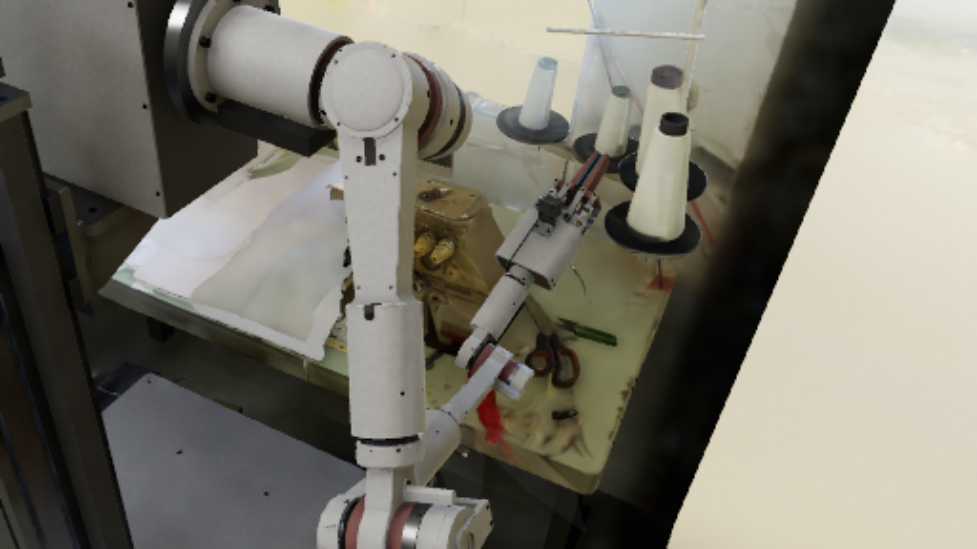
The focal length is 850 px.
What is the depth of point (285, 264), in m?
1.310
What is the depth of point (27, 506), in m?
1.037
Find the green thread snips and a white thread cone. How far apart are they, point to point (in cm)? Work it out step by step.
Green thread snips: pixel (577, 330), depth ≈ 140.8 cm
White thread cone: pixel (542, 103), depth ≈ 141.5 cm
Difference in the image plane ≈ 38.0 cm
Depth difference = 141.5 - 140.8 = 0.7 cm
Distance = √(difference in the image plane² + depth difference²) = √(38.0² + 0.7²) = 38.0 cm
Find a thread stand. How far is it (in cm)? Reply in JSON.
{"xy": [689, 237], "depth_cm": 117.8}
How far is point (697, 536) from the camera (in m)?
2.735
